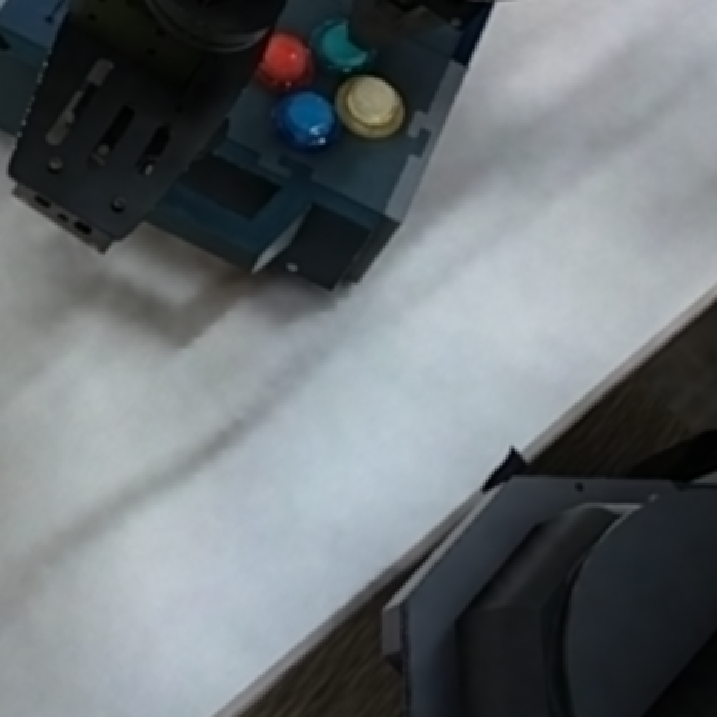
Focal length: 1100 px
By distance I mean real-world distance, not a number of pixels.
The distance from pixel (606, 493) to pixel (82, 130) is 0.256 m.
The distance between the camera and pixel (580, 665) comes out to 0.355 m.
Pixel (131, 186) has a depth from the camera of 0.362 m.
Taking pixel (534, 603) as the reference, pixel (297, 128) is farther away by 0.120 m.
